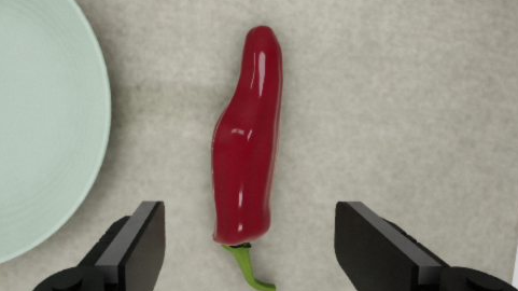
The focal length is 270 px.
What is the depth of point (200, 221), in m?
0.189
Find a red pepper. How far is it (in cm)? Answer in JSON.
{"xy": [249, 206], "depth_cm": 15.3}
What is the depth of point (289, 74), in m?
0.184
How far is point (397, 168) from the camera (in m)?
0.190
